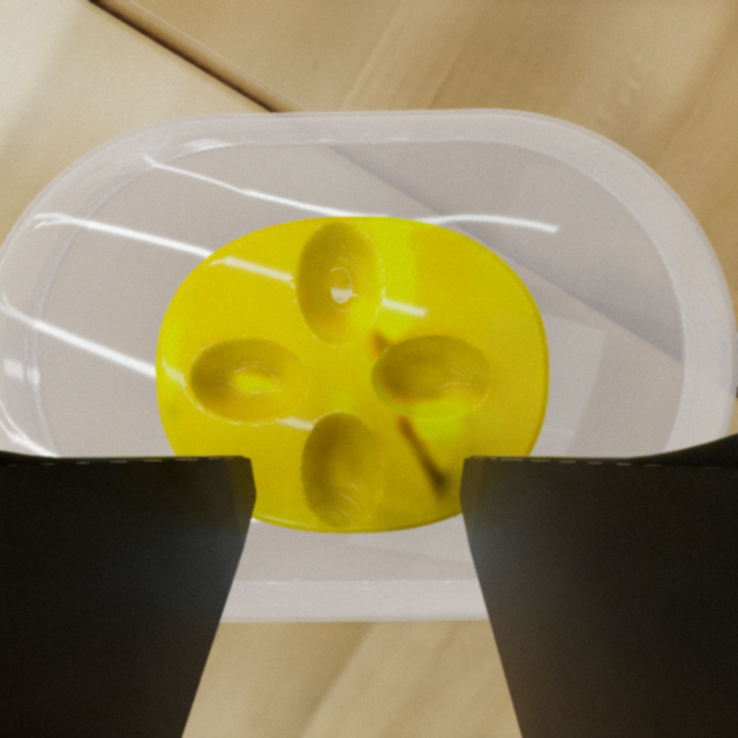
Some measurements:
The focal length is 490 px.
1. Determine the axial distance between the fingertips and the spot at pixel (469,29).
135 mm
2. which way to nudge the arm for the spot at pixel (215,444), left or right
left
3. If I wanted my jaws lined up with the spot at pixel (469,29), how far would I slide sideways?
right: 38 mm
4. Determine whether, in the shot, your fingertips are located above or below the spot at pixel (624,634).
above
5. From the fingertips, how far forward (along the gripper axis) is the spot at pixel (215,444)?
24 mm
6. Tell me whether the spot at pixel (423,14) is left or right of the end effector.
right
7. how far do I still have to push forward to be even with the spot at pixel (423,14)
137 mm
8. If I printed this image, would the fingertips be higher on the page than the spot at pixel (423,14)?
no
